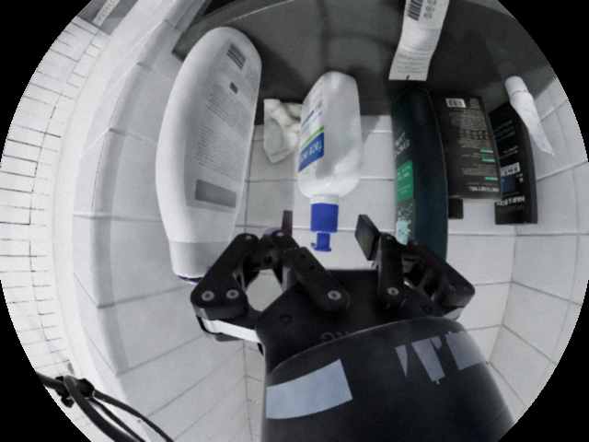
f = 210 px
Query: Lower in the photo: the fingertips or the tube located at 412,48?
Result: The fingertips
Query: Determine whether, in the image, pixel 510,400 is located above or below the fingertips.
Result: Below
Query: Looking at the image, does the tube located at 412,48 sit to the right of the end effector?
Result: Yes
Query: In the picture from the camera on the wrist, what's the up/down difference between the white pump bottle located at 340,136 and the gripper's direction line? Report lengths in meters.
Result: 0.068 m up
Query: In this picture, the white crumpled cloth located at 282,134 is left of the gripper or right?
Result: Left
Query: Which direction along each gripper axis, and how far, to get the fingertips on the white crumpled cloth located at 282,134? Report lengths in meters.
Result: 0.041 m left, then 0.065 m up, then 0.167 m forward
